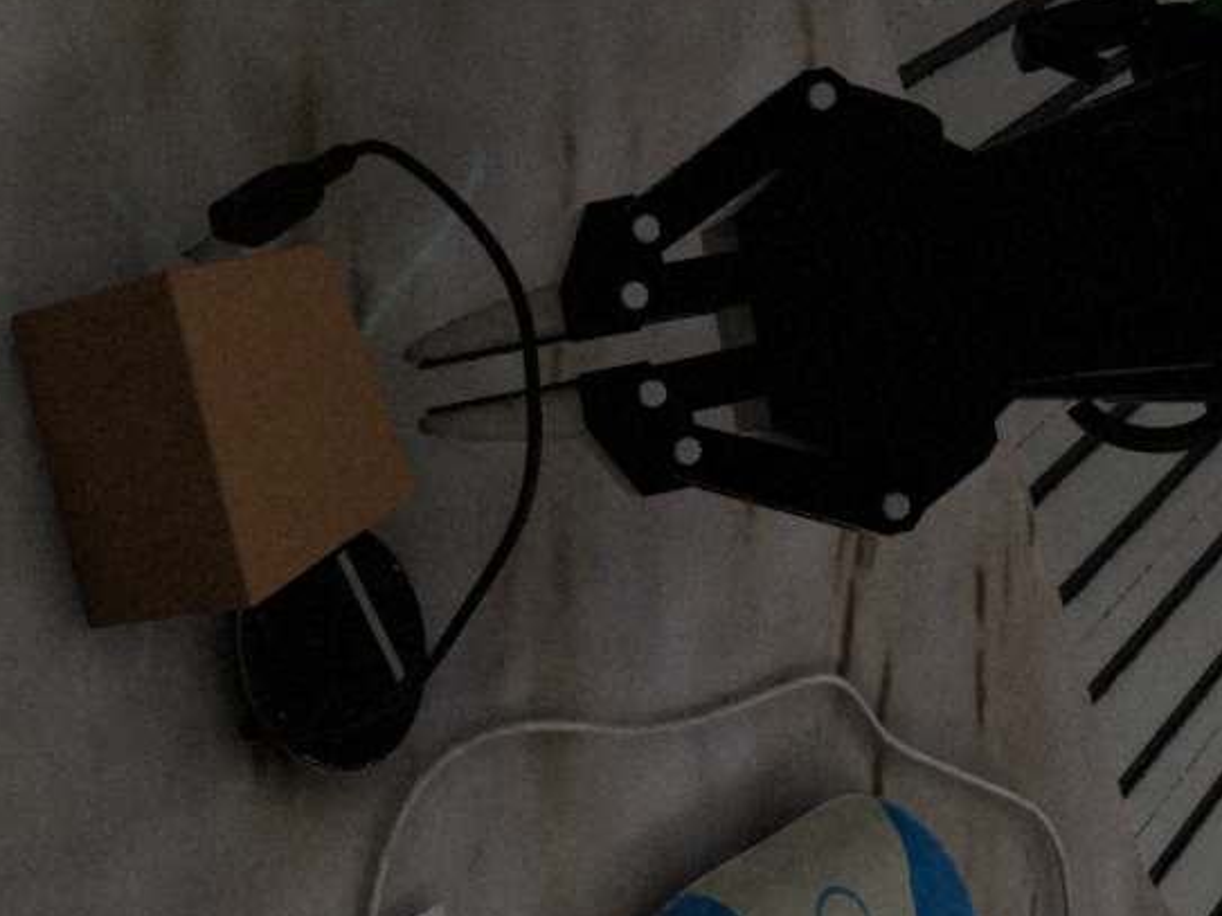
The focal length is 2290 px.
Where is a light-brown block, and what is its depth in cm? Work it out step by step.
Pixel: (244, 421)
Endpoints: (49, 479), (382, 394)
Size in pixels = √((382 - 49)² + (479 - 394)²) = 344 px
True size ≈ 7.5 cm
Depth = focal length × true size / size in pixels = 2290 × 7.5 / 344 = 49.9 cm
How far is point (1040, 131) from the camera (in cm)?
51.0
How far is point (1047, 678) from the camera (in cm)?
82.0
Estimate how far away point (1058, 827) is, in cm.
81.5
